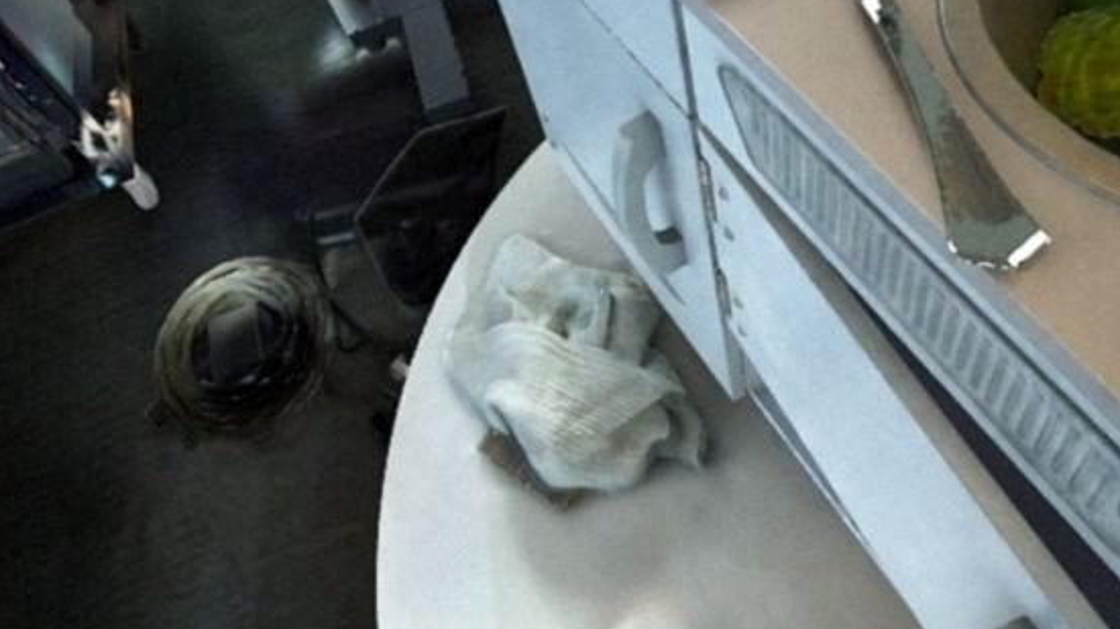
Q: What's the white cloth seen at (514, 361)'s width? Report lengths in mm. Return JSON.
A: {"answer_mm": 150}
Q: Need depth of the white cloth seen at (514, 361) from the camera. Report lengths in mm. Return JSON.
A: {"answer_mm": 715}
